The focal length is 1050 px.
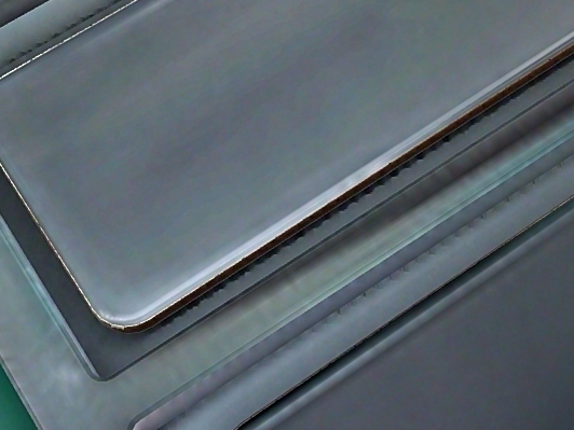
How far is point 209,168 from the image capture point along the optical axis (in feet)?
0.803

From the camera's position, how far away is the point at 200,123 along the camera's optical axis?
0.249m

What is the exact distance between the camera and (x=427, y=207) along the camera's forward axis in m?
0.231

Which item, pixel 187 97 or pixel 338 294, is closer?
pixel 338 294

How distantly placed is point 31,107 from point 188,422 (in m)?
0.084

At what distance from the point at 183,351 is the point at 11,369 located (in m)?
0.036

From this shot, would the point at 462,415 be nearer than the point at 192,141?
Yes

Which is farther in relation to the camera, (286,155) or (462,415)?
(286,155)

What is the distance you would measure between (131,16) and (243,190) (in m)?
0.055

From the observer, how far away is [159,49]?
0.843ft

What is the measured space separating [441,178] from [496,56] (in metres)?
0.039

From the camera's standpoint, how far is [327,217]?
249mm

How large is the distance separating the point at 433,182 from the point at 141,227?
0.067m

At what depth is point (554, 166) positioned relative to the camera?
0.251 m

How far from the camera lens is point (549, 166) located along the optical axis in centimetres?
24.9

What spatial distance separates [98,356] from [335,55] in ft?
0.297

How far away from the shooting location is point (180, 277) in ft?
0.771

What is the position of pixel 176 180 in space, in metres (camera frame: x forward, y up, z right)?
(0.244, 0.008, -0.026)

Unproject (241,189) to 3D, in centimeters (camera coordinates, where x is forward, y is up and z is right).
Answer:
(24.2, 0.6, -1.1)

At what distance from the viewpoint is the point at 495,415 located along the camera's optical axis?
22.2 centimetres

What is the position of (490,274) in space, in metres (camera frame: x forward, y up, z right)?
(0.233, -0.013, 0.045)
